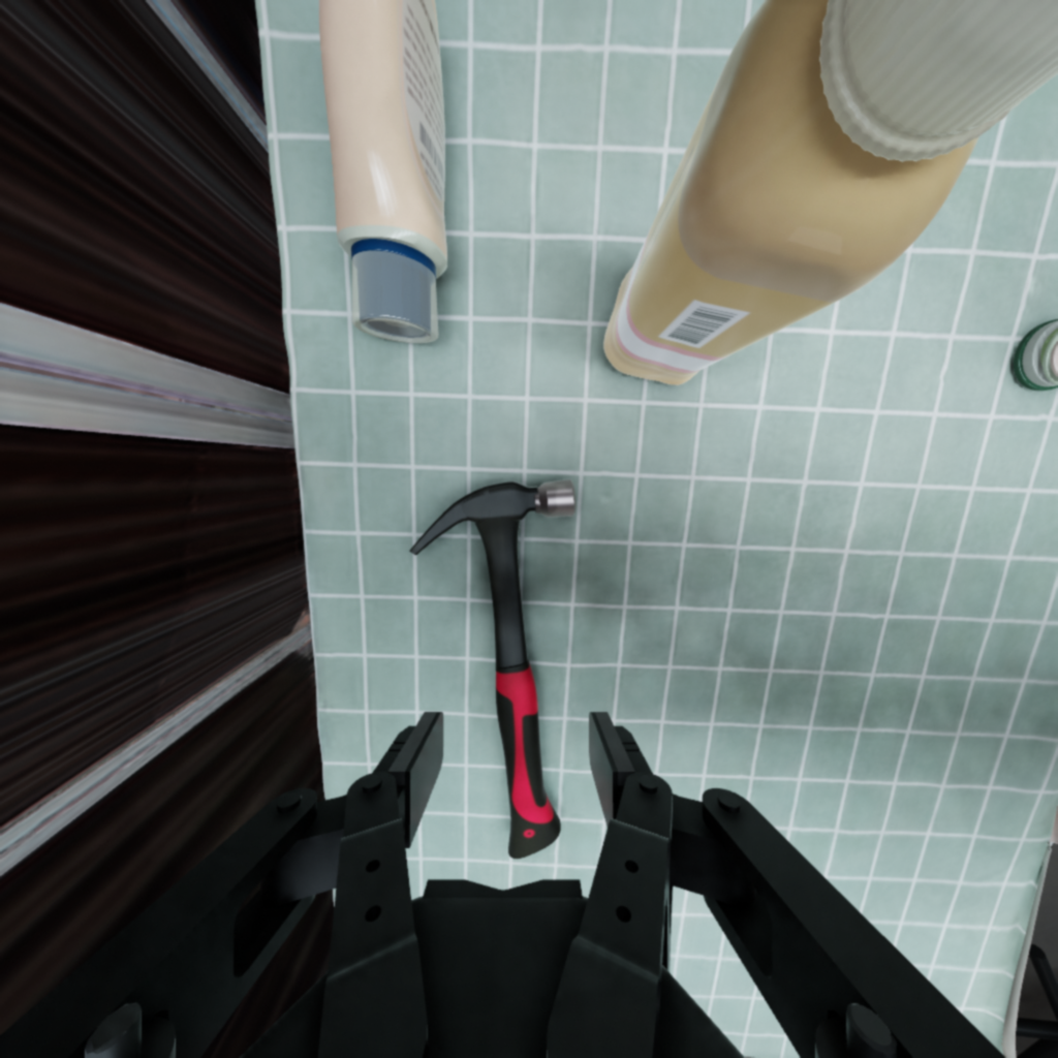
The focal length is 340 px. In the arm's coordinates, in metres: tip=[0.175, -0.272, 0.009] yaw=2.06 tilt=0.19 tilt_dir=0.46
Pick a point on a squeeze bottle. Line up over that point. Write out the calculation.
Squeeze bottle: at (400, 80)
Where the gripper would land: (522, 622)
Gap right in the picture ≈ -0.049 m
Gap up in the picture ≈ 0.266 m
Picture right, in the arm's axes = (cos(yaw), sin(yaw)) = (cos(2.06), sin(2.06)) = (-0.470, 0.883)
Picture up, in the arm's axes = (-sin(yaw), cos(yaw)) = (-0.883, -0.470)
Move = gap right × picture right + gap up × picture up = -0.049 × (-0.470, 0.883) + 0.266 × (-0.883, -0.470) = (-0.212, -0.168) m
New position = tip + move = (0.175, -0.272) + (-0.212, -0.168) = (-0.037, -0.440) m
Length of the move = √((-0.212)² + (-0.168)²) = 0.270 m
Lined up to begin with (within 0.02 m)? 0.270 ≥ 0.02, so no
